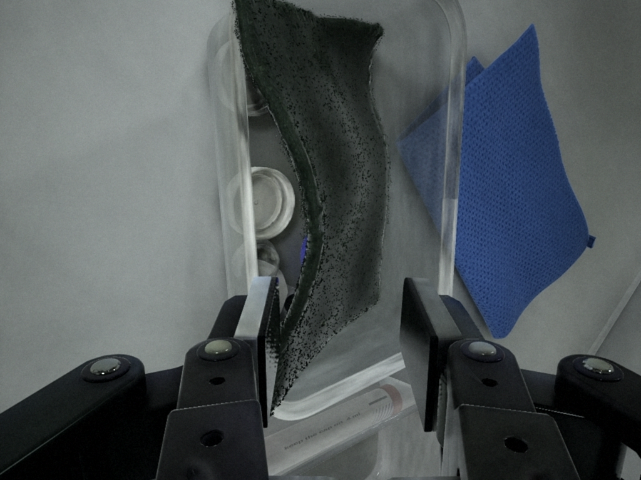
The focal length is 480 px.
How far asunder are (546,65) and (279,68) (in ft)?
0.94

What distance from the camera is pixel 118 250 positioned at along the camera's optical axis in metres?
0.19

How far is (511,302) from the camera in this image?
1.157 ft

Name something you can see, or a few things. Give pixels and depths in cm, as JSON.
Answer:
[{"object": "dark green cloth", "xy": [290, 60], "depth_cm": 15.1}]

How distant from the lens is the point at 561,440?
5.7cm

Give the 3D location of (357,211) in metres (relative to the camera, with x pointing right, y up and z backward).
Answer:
(0.015, 0.012, -0.196)

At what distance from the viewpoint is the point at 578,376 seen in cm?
7.8

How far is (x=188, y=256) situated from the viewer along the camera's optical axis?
0.21 metres

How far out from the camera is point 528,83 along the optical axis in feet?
0.94

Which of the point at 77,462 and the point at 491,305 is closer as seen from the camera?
the point at 77,462

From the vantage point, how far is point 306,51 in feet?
0.55

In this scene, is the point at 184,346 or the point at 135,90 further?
the point at 184,346

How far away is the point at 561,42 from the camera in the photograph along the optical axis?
0.36 m

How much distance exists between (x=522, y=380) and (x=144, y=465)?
2.54 inches

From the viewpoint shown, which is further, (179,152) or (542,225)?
(542,225)

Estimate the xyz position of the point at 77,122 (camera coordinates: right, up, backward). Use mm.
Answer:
(-87, 42, -171)

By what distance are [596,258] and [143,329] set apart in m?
0.45
